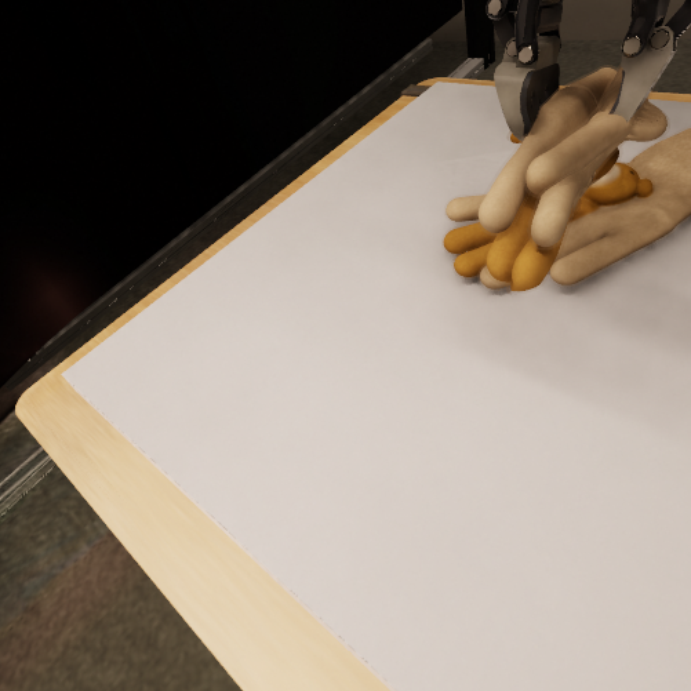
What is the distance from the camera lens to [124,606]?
3.162 feet

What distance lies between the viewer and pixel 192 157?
134.2 cm

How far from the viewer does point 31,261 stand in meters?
1.143

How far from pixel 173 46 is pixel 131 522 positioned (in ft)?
3.844

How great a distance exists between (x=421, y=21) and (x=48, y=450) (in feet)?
5.786

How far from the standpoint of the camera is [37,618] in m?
0.982

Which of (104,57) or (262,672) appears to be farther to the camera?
(104,57)

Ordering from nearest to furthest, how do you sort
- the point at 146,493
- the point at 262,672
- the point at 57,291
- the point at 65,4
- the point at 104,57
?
the point at 262,672 < the point at 146,493 < the point at 65,4 < the point at 104,57 < the point at 57,291

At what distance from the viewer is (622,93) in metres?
0.299

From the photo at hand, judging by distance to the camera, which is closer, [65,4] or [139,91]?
[65,4]

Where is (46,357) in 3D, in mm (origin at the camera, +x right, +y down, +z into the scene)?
(-841, 36, 1517)

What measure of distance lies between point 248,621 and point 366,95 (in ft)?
6.871

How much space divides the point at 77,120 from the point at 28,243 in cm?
26.6

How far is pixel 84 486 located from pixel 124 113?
104.7 cm

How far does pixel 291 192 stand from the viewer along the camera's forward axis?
0.604m

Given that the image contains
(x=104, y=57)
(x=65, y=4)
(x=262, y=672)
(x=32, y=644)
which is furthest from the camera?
(x=104, y=57)

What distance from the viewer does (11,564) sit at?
107.7 cm

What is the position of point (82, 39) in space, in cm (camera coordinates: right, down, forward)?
(-51.5, -59.2, 109.4)

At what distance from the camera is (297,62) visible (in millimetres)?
1490

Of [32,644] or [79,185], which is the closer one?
[32,644]

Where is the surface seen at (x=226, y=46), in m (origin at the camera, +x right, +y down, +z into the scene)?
(-0.279, -0.684, 1.327)

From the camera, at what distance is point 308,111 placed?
1564 millimetres

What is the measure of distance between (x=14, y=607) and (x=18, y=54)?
1021 millimetres
